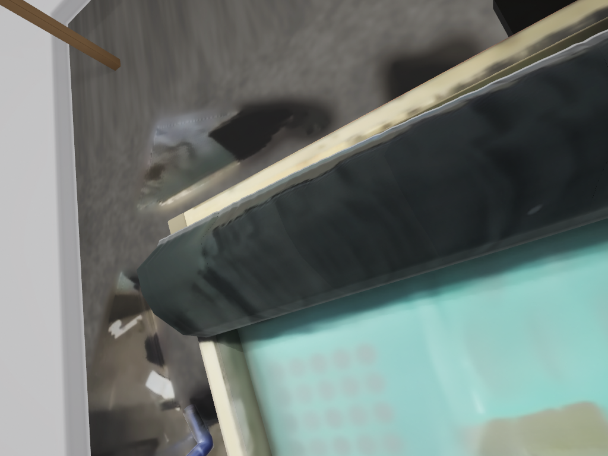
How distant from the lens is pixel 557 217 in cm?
21.8

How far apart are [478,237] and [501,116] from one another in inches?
3.20

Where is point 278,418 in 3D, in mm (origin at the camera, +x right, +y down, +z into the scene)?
(-29, 218, 392)

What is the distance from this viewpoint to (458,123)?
211mm

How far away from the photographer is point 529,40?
24.8 cm

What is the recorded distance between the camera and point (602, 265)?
257 mm

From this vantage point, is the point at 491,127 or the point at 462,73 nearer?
the point at 491,127

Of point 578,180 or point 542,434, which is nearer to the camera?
point 578,180

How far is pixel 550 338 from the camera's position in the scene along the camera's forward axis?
273 millimetres

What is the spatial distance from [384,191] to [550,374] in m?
0.201

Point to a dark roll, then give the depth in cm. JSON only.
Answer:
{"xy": [193, 301], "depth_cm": 33.0}

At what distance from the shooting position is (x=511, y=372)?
0.285m

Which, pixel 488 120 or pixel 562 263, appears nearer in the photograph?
pixel 488 120

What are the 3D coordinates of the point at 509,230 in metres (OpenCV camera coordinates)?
(0.137, 0.001, 0.229)

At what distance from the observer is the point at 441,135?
218mm

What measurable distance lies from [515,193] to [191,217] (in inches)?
12.88

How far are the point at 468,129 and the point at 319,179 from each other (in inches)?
4.44

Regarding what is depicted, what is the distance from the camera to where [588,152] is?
0.180 metres
